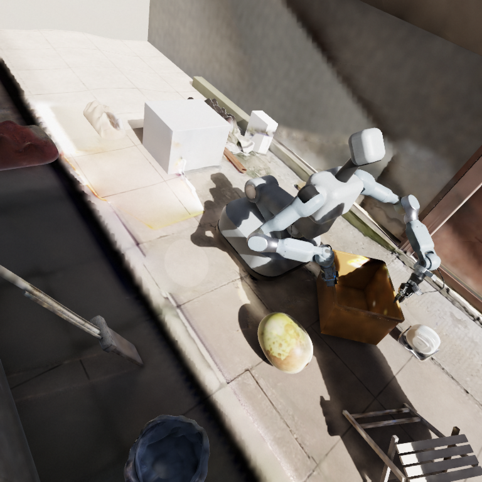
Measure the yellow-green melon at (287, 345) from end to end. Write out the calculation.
Real span ≈ 31.2 cm
Edge pixels: (262, 320), (307, 365)
Span in the image = √((307 - 262)² + (365 - 320)²) = 64 px
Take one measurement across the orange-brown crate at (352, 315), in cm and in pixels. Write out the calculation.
Real span ≈ 50.2 cm
Edge pixels: (316, 289), (400, 307)
Span in the image = √((400 - 316)² + (307 - 289)²) = 86 px
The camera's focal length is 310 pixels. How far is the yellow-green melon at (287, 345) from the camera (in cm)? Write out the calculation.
Depth = focal length · real span / span in the image = 310 · 31.2 / 64 = 151.1 cm
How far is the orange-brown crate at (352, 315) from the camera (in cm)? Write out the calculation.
Depth = focal length · real span / span in the image = 310 · 50.2 / 86 = 181.0 cm
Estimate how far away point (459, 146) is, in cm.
211.3
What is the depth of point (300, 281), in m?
2.161
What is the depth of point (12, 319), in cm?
148.7
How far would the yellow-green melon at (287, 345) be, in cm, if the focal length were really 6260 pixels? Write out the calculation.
Depth = focal length · real span / span in the image = 6260 · 31.2 / 64 = 3051.8 cm
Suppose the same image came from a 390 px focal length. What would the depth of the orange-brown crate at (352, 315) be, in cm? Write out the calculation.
Depth = focal length · real span / span in the image = 390 · 50.2 / 86 = 227.7 cm
